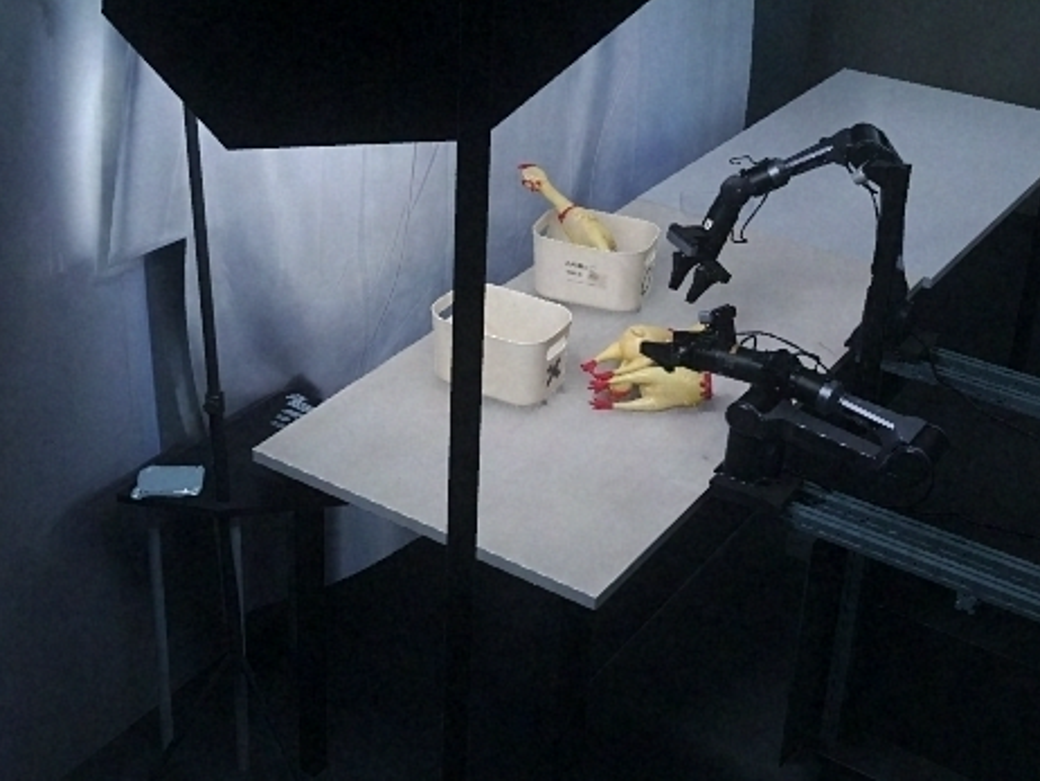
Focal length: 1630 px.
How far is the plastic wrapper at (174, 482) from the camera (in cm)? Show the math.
Physical size ≈ 11.7 cm
Opposite edges: (137, 482), (202, 482)
Apparent size = 202 − 137 = 65 px
Distance = focal length × physical size ÷ apparent size = 1630 × 11.7 ÷ 65 = 293.4 cm
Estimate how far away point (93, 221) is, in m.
2.853
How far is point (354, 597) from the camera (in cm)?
371.3
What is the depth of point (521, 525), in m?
2.688
